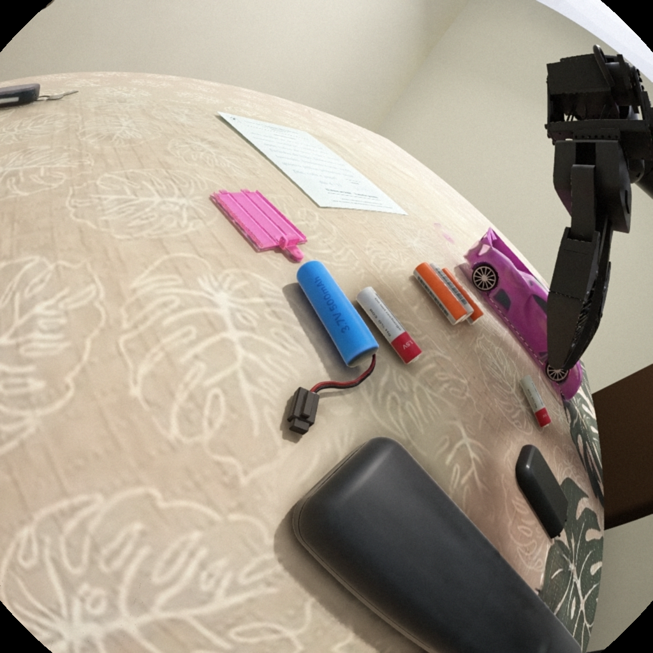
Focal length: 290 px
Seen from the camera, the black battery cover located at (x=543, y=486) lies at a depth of 12.2 centimetres.
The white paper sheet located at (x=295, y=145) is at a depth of 30.1 centimetres.
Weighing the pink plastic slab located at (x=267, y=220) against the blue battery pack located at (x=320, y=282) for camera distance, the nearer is the blue battery pack.
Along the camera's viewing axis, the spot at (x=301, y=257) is 15.0 centimetres out.
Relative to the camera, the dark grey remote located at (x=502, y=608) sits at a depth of 5.3 centimetres.
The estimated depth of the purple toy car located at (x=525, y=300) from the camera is 24.7 centimetres.
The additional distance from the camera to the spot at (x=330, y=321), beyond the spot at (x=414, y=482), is 4.3 centimetres.
